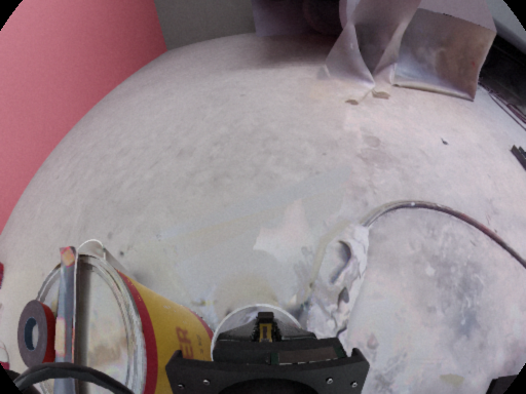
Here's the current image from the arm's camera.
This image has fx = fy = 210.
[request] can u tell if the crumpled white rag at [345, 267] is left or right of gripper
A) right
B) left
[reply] A
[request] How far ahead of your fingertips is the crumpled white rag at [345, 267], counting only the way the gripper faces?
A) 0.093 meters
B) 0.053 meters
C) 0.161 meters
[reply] A
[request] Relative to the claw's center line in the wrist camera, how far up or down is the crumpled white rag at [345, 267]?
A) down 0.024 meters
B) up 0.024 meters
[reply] B
